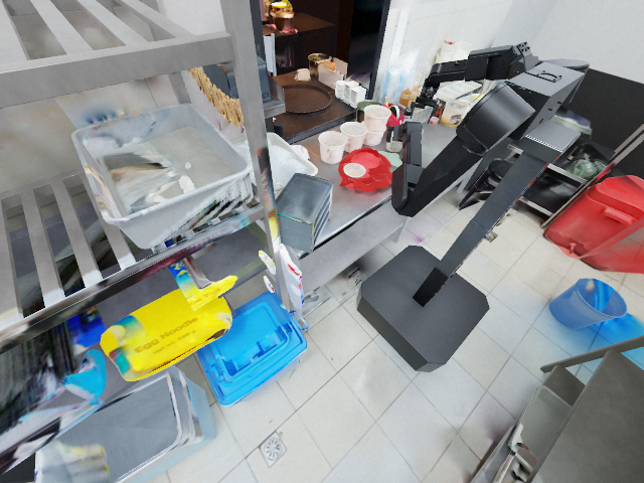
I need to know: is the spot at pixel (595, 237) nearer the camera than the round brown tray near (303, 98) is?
no

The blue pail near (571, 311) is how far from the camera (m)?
1.63

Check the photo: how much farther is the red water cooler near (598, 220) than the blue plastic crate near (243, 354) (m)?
0.72

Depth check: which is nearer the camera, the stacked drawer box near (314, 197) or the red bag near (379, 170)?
stacked drawer box

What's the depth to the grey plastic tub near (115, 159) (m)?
0.78

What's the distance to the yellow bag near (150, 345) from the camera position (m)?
0.87

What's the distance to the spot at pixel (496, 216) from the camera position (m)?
0.91

